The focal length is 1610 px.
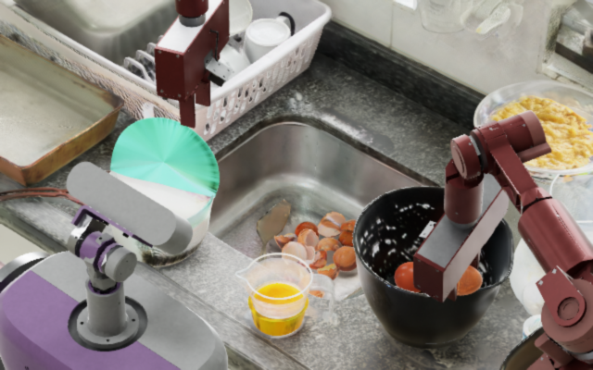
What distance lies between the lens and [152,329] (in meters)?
1.84

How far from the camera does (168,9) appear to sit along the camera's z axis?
9.079ft

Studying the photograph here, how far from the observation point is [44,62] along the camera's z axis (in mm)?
2743

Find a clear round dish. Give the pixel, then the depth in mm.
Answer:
(510, 96), 2451 mm

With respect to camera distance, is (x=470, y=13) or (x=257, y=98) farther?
(x=257, y=98)

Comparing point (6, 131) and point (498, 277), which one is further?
point (6, 131)

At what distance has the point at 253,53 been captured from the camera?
8.946 feet

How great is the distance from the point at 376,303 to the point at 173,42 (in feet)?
1.53

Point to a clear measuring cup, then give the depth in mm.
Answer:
(261, 270), 2363 mm

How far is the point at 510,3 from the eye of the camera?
2.49 meters

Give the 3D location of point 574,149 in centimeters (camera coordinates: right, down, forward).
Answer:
(40.9, -5.3, 237.2)

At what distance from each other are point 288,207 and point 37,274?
0.90m

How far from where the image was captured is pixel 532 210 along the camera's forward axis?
1772mm

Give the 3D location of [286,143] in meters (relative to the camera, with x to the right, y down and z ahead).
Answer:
(-0.017, -0.071, 2.771)

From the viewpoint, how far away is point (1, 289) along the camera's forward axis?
76.14 inches

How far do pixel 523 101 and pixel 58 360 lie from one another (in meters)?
0.95

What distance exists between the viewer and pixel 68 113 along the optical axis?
8.925ft

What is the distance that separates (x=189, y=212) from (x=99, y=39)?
416mm

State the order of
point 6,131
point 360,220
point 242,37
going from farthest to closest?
point 242,37
point 6,131
point 360,220
